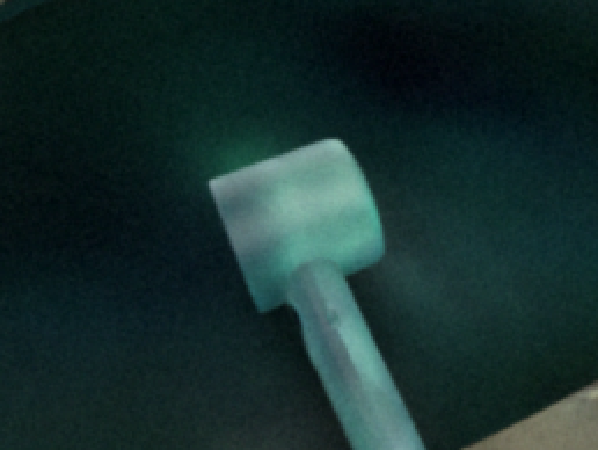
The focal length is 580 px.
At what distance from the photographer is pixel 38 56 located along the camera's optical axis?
0.326 meters

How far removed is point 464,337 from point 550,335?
0.037 meters

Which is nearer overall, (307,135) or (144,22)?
(307,135)

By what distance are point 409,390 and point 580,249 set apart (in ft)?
0.330

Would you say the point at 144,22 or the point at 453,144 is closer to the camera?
the point at 453,144

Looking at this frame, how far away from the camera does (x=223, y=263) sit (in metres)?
0.250

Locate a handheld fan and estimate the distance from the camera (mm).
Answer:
[281, 253], 198 mm

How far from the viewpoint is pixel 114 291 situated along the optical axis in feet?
0.818

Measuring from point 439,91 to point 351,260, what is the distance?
0.397 ft

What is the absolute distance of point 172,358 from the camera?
233 millimetres

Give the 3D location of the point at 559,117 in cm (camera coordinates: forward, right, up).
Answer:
(26.9, 13.2, 5.6)

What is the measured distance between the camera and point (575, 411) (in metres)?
0.202

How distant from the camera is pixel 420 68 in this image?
0.290 m

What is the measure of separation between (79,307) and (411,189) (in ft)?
0.524

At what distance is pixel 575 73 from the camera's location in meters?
0.281

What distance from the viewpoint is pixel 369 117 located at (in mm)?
278

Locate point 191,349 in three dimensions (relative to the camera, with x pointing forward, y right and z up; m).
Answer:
(0.234, -0.045, -0.051)
